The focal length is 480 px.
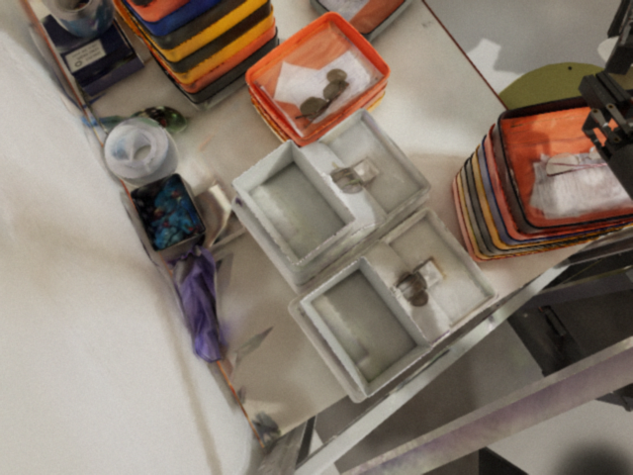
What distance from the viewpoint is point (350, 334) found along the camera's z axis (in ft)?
2.400

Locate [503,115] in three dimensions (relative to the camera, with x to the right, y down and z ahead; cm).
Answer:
(26.5, -17.3, 68.5)

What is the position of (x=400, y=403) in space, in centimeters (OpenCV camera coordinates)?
(12.8, 25.3, 73.9)

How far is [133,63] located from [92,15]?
113 millimetres

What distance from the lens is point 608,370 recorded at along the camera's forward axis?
357 millimetres

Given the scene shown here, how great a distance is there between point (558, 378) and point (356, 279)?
382 millimetres

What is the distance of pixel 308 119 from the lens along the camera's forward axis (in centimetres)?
91.0

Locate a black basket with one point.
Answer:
(171, 181)

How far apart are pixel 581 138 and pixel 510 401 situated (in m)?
0.460

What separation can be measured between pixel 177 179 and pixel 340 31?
426mm

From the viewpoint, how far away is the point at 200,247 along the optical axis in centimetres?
90.0

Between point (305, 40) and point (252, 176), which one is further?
point (305, 40)

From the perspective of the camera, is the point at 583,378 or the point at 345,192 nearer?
the point at 583,378

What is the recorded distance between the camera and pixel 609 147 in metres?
0.571

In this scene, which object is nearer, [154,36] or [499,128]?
[499,128]

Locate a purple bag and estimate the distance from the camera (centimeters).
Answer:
[197, 281], 87.8 centimeters

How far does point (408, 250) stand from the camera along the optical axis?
2.695 feet

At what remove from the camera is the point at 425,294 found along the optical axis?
79.4 cm

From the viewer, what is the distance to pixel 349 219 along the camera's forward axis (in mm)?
725
